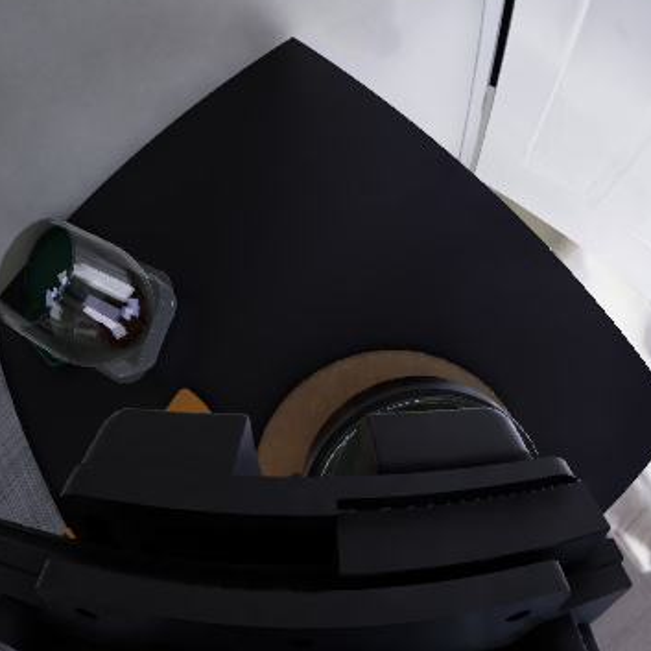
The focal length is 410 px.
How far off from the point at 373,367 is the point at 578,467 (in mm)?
163

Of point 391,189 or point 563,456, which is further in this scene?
point 391,189

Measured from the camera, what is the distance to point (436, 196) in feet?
0.95

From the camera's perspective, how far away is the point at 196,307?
307 mm

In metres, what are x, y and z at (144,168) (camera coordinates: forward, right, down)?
(0.345, -0.172, -0.147)

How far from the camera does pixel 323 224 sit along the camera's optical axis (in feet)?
0.99

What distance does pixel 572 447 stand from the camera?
9.46 inches

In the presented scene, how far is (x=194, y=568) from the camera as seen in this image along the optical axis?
3.7 centimetres

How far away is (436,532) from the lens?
36mm

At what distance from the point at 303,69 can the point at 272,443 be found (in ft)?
1.08

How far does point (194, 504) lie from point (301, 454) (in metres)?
0.24

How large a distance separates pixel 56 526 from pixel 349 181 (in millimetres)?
398

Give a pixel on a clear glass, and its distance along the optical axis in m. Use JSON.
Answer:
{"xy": [37, 275], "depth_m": 0.238}

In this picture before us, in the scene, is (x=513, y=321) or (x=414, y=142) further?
(x=414, y=142)

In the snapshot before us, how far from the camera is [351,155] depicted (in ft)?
1.01

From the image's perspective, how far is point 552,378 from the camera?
0.25 metres

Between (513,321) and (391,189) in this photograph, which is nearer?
(513,321)

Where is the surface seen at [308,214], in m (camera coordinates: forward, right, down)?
(0.305, -0.013, -0.084)
